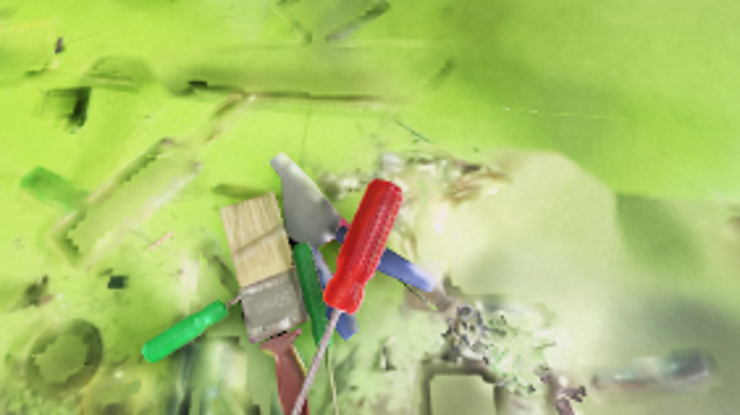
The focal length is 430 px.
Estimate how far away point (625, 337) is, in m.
0.357
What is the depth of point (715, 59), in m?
0.473
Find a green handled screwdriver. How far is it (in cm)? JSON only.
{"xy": [185, 327], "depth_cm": 34.7}
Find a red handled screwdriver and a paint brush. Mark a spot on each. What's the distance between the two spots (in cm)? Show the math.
Red handled screwdriver: pixel (381, 219), depth ≈ 33.8 cm
Paint brush: pixel (274, 277), depth ≈ 35.7 cm
Gap across the image ≈ 9.9 cm
Depth gap = 35.7 - 33.8 = 1.9 cm
Straight-line distance = sqrt(gap across the image^2 + depth gap^2) = sqrt(9.9^2 + 1.9^2) = 10.1 cm
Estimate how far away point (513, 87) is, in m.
0.462
